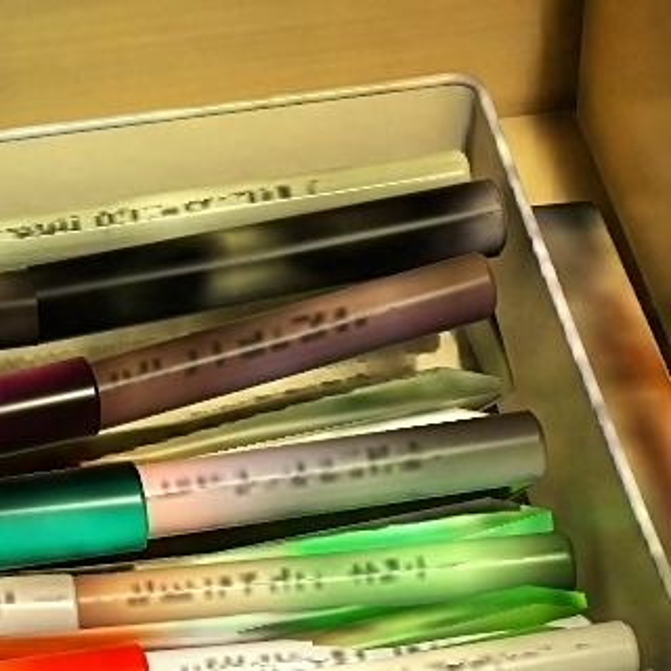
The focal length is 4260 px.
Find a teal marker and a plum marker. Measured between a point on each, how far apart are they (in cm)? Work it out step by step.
Teal marker: at (34, 506), depth ≈ 80.1 cm
Plum marker: at (202, 359), depth ≈ 82.9 cm
Gap across the image ≈ 4.2 cm
Depth gap = 82.9 - 80.1 = 2.8 cm
Straight-line distance = √(gap across the image² + depth gap²) = √(4.2² + 2.8²) = 5.0 cm
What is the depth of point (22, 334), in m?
0.84
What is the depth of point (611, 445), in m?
0.80
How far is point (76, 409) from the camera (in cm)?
82.4
